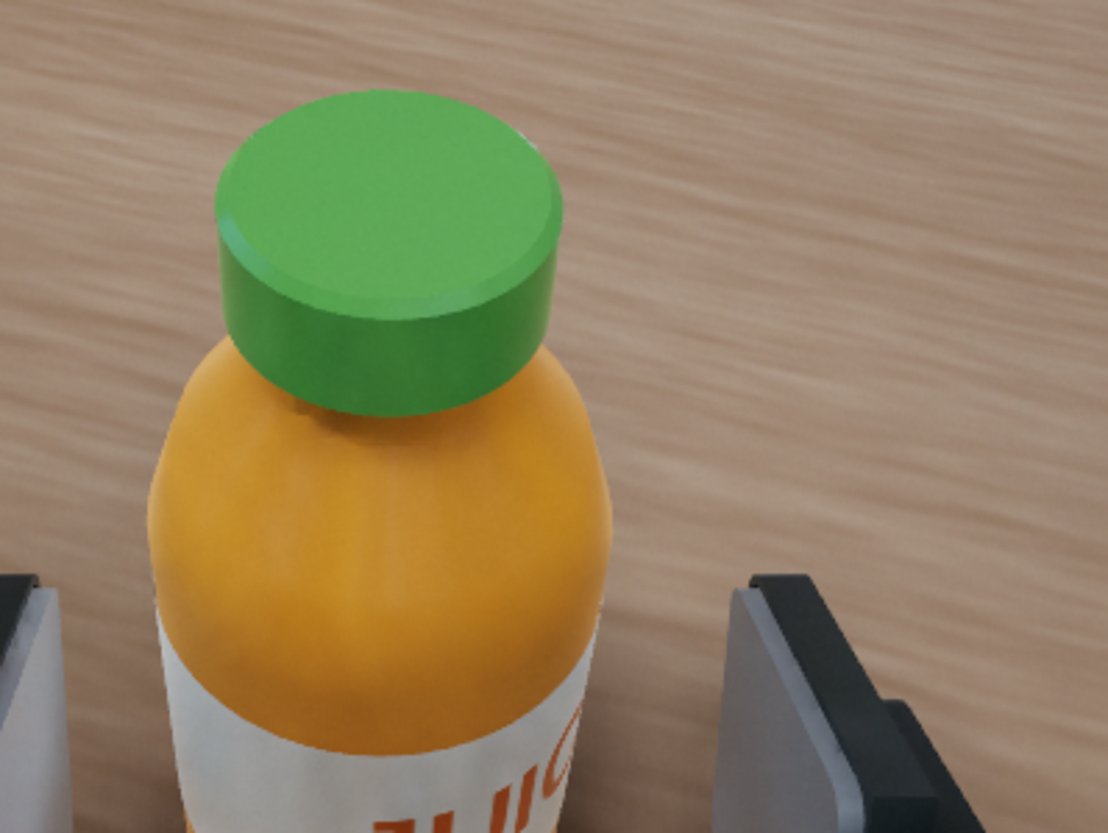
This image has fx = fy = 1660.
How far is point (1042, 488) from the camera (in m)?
0.228
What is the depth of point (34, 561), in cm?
21.9
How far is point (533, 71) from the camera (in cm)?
29.4
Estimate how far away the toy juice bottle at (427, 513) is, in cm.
14.3
